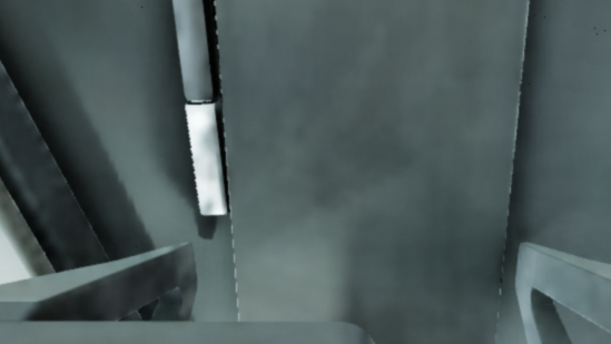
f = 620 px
Is it pixel (551, 314) or pixel (62, 301) that's farther from the camera? Answer: pixel (551, 314)
I want to know how far pixel (395, 237) is from the camera. A rough figure will do. Answer: 7 in
I need the actual distance from pixel (167, 305) to the small slim stick @ (206, 127), not the on-screen one. A rough figure will do. Answer: 2 in
Depth estimate for the small slim stick @ (206, 127), please. A rough figure will do. Answer: 6 in
Pixel (167, 305) — depth? A rough figure will do. Answer: 6 in
Between pixel (106, 40) and pixel (62, 301), how far is it? A rough figure will do. Answer: 3 in
